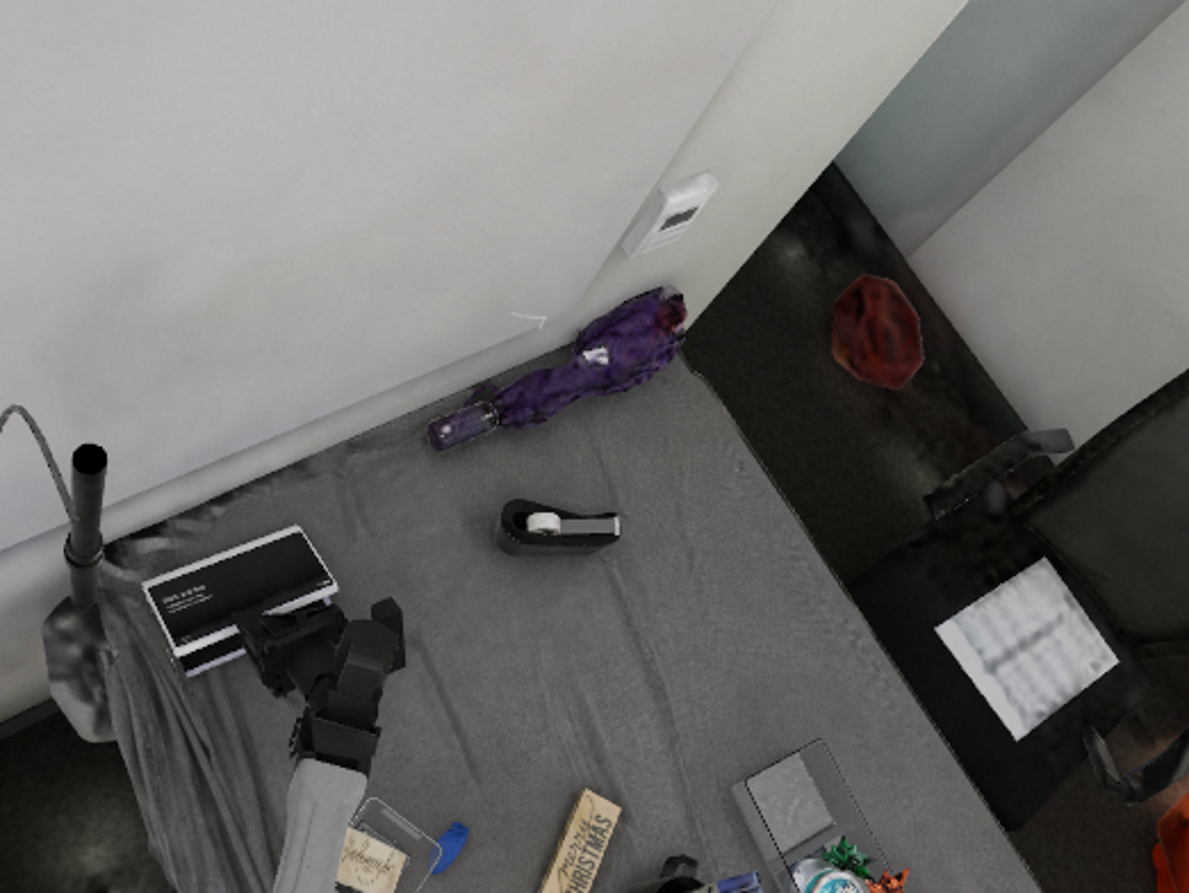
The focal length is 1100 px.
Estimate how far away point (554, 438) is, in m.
1.539
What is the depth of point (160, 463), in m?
1.157
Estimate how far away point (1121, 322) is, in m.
2.377
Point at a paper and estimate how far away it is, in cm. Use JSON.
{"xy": [1035, 636], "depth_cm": 197.8}
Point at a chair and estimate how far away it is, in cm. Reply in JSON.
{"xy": [1158, 586], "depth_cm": 194.2}
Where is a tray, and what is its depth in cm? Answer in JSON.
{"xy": [775, 796], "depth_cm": 141.0}
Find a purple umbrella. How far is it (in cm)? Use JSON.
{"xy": [641, 320], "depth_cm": 154.3}
